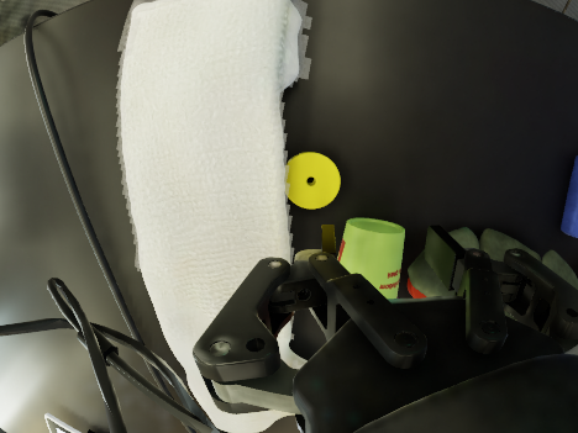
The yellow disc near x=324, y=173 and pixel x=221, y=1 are 4.7 inches apart.
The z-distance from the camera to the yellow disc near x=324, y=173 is 7.0 inches.
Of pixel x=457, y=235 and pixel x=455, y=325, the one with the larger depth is pixel x=457, y=235.
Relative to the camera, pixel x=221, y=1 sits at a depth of 5.2 inches.
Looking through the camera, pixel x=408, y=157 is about 7.1 inches away.
